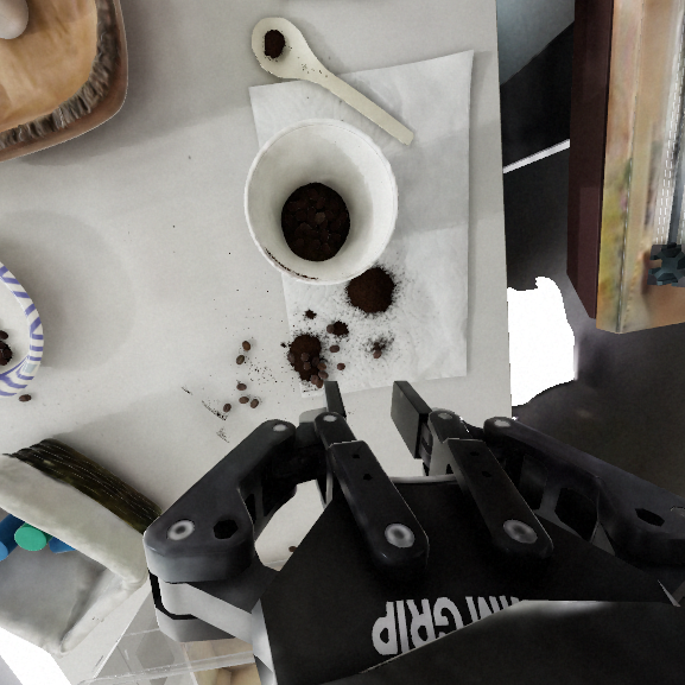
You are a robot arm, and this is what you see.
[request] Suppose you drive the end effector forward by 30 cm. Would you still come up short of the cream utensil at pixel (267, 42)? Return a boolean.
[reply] False
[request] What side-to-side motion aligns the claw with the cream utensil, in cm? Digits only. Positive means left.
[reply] 5.4
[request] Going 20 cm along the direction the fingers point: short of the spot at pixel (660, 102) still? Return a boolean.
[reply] False
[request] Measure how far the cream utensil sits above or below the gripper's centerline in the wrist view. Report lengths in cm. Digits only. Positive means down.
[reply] -22.8
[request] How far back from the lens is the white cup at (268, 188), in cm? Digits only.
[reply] 21.8
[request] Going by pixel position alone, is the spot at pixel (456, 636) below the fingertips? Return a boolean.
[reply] True
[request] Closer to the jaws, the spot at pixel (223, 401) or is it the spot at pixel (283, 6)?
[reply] spot at pixel (223, 401)
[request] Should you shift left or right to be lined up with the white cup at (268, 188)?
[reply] left
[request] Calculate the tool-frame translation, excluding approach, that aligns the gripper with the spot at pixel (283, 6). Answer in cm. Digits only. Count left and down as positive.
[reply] (4.2, -25.5)
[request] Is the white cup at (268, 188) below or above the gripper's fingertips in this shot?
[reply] Above
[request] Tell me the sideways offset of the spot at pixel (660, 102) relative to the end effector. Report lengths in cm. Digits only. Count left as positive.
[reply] -28.0
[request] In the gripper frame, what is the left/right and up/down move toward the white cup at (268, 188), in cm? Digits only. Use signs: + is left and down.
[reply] (5.2, -11.4)
